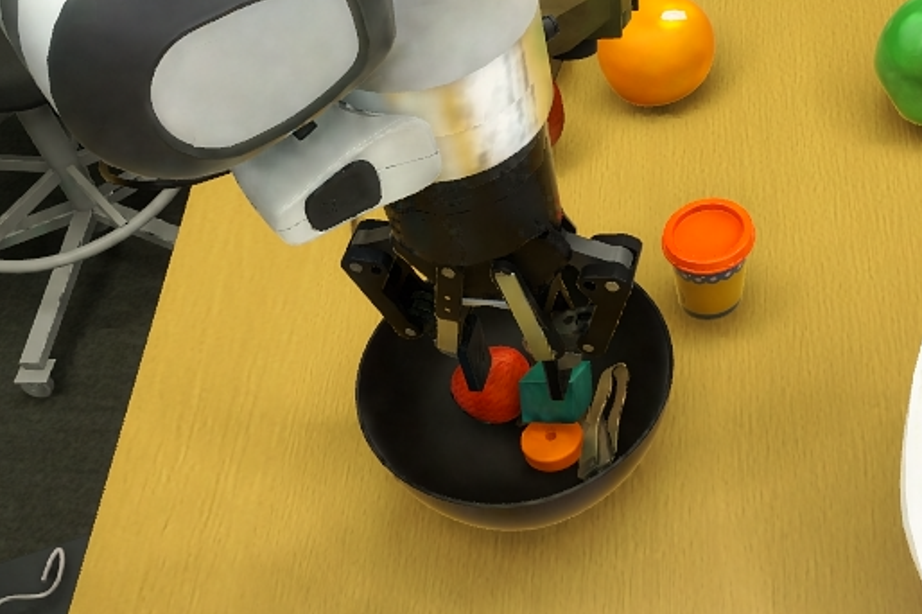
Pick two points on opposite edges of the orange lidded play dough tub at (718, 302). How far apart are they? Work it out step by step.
Real size ≈ 3.6 cm
Edge pixels: (678, 293), (742, 287)
Size in pixels = √((742 - 678)² + (293 - 287)²) = 64 px
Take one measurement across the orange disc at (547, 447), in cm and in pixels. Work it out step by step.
Real size ≈ 3.3 cm
Edge pixels: (521, 447), (581, 447)
Size in pixels = 581 - 521 = 60 px
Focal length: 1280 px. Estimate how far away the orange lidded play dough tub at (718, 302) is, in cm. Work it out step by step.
Distance = focal length × real size / size in pixels = 1280 × 3.6 / 64 = 72.0 cm
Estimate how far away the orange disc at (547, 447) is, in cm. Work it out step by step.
Distance = focal length × real size / size in pixels = 1280 × 3.3 / 60 = 70.4 cm
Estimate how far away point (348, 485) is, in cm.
73.8
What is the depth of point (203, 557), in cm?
73.1
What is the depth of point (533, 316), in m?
0.579
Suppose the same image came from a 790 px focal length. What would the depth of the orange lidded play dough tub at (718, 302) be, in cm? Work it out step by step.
Distance = focal length × real size / size in pixels = 790 × 3.6 / 64 = 44.4 cm
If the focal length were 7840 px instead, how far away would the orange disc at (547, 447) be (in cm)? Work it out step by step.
Distance = focal length × real size / size in pixels = 7840 × 3.3 / 60 = 431.2 cm
